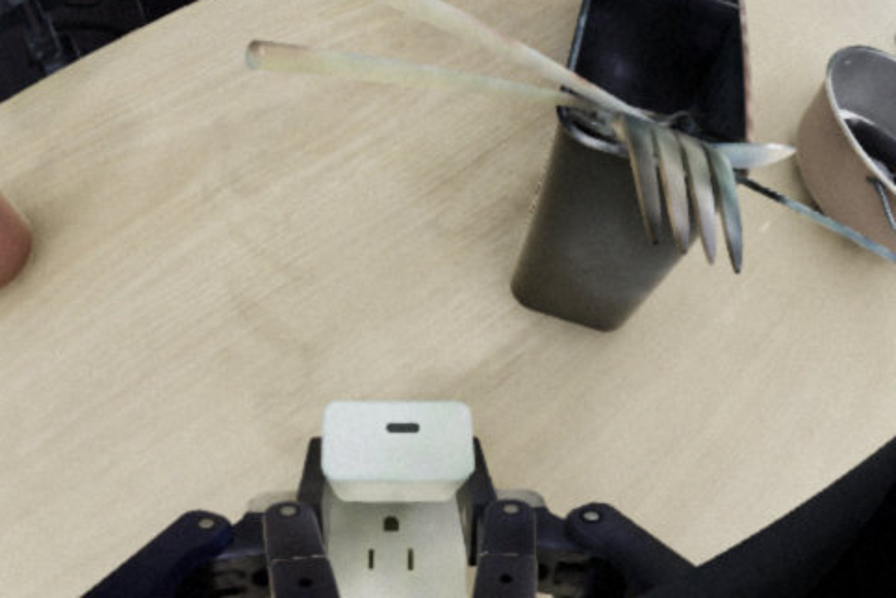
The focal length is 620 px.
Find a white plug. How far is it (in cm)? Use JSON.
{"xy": [375, 446], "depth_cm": 14.5}
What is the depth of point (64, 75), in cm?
33.4
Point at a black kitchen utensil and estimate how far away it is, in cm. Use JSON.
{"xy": [876, 151], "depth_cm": 26.6}
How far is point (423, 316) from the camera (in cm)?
25.3
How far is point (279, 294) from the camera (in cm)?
25.8
